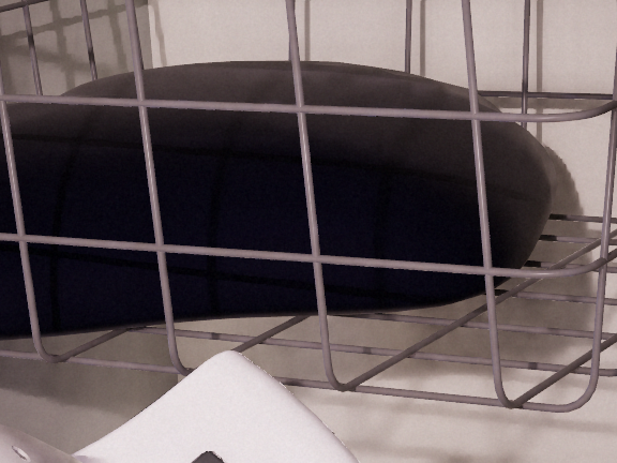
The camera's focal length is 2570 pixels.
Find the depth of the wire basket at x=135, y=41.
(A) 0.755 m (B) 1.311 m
A
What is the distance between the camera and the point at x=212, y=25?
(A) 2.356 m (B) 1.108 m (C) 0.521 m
B
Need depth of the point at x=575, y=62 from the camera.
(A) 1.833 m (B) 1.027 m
B
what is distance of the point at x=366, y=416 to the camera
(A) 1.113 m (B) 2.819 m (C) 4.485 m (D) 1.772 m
A
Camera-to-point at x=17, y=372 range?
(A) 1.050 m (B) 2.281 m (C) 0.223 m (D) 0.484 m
A
